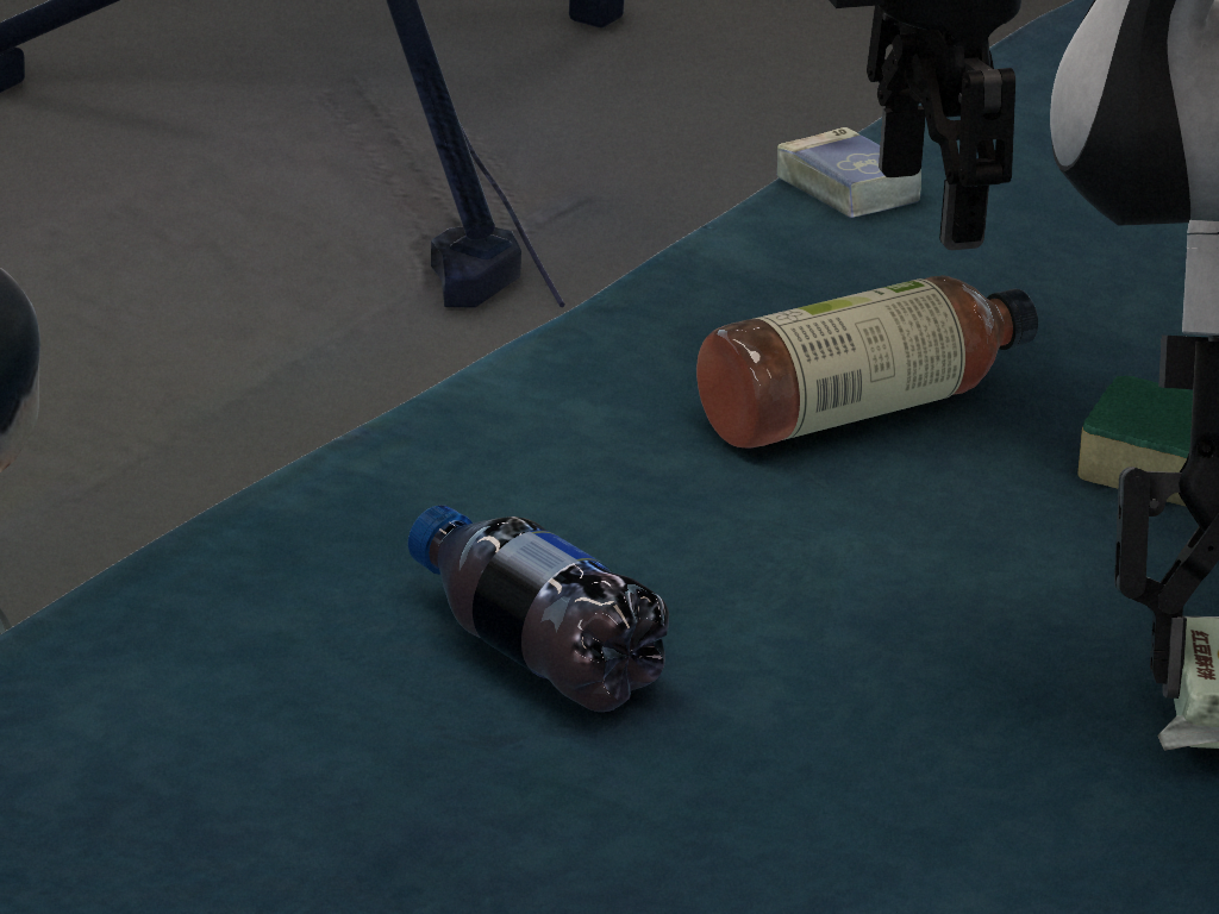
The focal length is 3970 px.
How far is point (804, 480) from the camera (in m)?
2.035
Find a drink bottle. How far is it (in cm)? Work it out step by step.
Position in the image: (875, 364)
Endpoints: (699, 395), (1011, 321)
Apparent span = √((1011 - 699)² + (395 - 321)²) = 321 px
Real span ≈ 17.8 cm
Distance from the camera = focal length × real span / apparent span = 3970 × 17.8 / 321 = 220.1 cm
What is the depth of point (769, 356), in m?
2.030
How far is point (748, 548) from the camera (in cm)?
197.1
